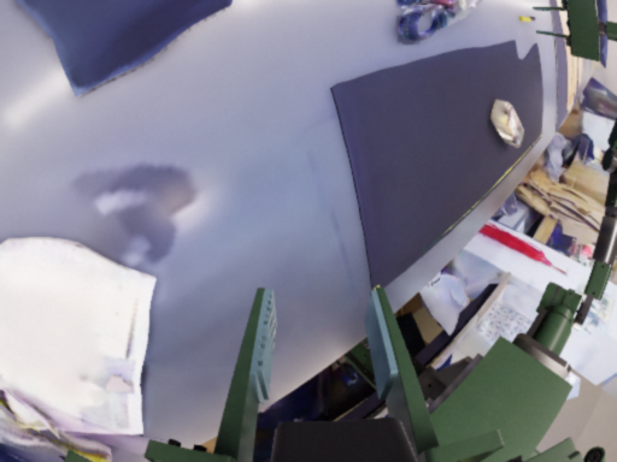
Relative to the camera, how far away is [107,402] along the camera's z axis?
235 mm

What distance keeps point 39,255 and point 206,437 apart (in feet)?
1.30

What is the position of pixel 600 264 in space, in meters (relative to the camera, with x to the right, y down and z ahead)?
(0.690, 0.078, 0.397)

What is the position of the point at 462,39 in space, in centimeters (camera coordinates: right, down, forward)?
(23.6, -29.5, 31.3)

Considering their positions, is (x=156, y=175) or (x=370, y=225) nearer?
(x=156, y=175)

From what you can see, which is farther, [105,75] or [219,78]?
[219,78]

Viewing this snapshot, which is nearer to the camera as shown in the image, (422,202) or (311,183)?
(311,183)

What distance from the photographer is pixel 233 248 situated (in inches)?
10.35

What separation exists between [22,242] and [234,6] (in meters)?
0.26

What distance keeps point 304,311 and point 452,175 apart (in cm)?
31.8

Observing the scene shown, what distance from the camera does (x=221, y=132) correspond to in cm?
21.3

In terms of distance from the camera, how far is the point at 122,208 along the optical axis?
0.629ft

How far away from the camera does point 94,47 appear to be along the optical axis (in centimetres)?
12.6

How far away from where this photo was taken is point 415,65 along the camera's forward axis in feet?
0.93

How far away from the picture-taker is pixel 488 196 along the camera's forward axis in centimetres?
54.1

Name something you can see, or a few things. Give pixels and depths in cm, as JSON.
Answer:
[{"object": "long thin strip", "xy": [106, 451], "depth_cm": 24.5}, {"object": "dark fabric panel", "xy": [400, 172], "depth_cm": 34.1}]

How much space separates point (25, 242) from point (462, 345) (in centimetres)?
155.4

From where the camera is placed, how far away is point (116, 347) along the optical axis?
222mm
